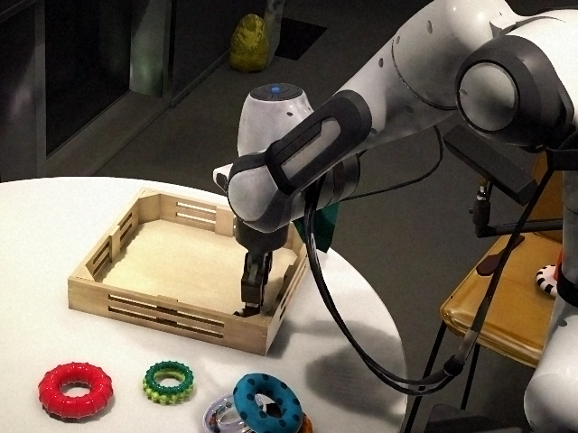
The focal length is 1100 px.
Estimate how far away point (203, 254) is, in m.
1.743
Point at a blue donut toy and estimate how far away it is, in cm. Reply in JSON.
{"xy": [256, 383], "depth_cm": 139.1}
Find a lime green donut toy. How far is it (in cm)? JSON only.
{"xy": [178, 397], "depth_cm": 144.8}
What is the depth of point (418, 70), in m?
1.161
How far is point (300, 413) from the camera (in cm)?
139.3
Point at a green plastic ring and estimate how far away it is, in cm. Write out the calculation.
Pixel: (149, 372)
Edge pixels: (144, 377), (194, 377)
Apparent span = 194 - 144 = 50 px
Actual span ≈ 6.5 cm
Distance = focal length · actual span / apparent span = 1100 · 6.5 / 50 = 143.0 cm
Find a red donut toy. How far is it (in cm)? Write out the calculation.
Pixel: (82, 409)
Edge pixels: (39, 390), (112, 390)
Apparent span = 112 - 39 = 73 px
Actual span ≈ 9.4 cm
Distance = focal length · actual span / apparent span = 1100 · 9.4 / 73 = 141.6 cm
